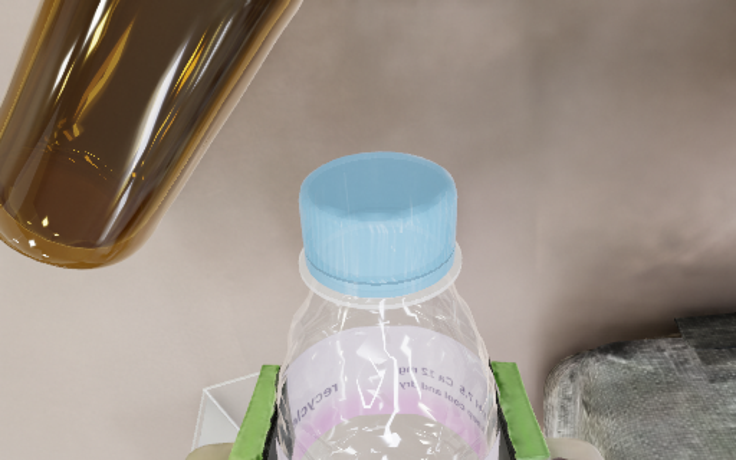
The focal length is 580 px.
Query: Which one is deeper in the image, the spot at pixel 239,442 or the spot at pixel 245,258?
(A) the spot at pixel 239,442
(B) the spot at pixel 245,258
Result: (B)
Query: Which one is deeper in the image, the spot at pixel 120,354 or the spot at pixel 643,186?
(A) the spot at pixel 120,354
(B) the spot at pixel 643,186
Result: (A)
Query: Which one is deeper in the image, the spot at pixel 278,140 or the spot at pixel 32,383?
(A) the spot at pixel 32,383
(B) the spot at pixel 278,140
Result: (A)
